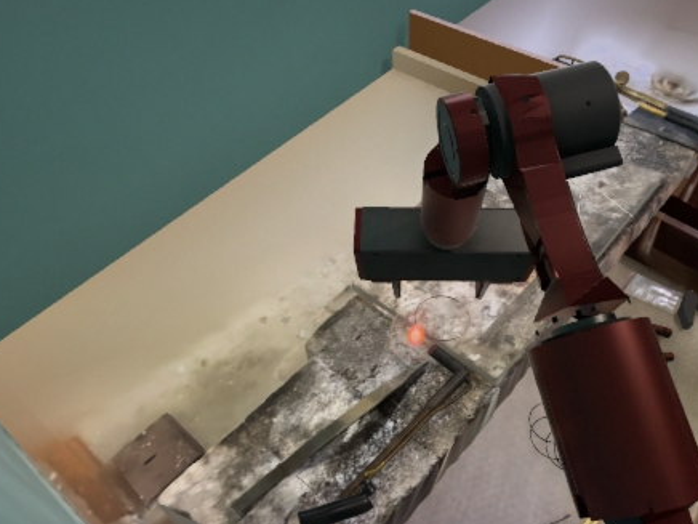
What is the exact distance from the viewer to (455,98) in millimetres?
368

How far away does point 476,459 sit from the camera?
0.77m

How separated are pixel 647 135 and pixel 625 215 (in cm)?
20.2

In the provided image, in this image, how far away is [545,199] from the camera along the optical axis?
353 millimetres

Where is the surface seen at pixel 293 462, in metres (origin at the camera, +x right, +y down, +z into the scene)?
(-0.051, 0.188, 0.572)

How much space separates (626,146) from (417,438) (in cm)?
55.8

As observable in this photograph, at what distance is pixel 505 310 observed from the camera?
66.9cm

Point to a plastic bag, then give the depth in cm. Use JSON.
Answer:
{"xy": [658, 290], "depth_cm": 92.5}

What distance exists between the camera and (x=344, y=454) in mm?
580

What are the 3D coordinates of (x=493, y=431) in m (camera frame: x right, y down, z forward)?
(0.192, 0.224, 0.789)

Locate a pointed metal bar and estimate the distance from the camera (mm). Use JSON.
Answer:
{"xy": [311, 454], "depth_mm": 575}

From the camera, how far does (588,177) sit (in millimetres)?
811

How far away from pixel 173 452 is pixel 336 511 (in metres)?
0.22

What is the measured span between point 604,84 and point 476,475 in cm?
54.6

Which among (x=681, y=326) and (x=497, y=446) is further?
(x=681, y=326)

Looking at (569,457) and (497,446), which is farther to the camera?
(497,446)

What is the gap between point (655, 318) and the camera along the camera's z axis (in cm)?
89.8

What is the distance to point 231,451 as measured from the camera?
0.59m

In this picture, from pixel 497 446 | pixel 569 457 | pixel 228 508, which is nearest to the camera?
pixel 569 457

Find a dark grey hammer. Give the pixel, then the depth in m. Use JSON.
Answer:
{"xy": [687, 319], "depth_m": 0.872}
